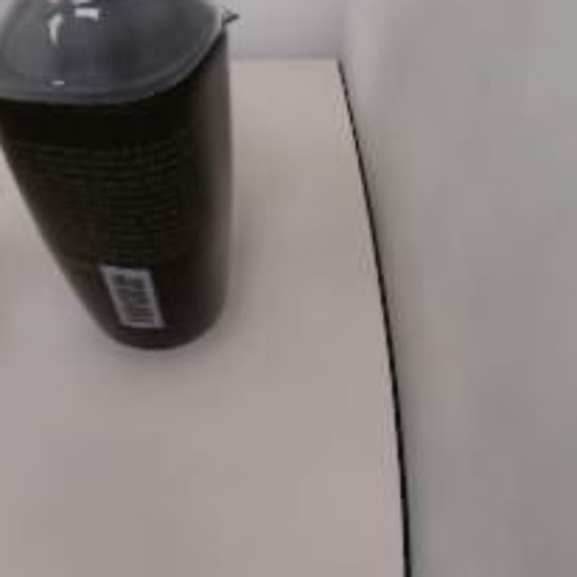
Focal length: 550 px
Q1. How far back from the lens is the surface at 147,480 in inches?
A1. 7.0 inches

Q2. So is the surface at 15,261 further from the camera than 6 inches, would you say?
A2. yes

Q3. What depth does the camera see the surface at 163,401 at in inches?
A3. 7.8 inches

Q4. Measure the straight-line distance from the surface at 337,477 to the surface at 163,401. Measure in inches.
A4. 2.7 inches

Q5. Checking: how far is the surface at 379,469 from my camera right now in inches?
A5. 7.3 inches

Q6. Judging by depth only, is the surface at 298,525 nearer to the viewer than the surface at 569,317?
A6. no

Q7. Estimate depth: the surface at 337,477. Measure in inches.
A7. 7.2 inches

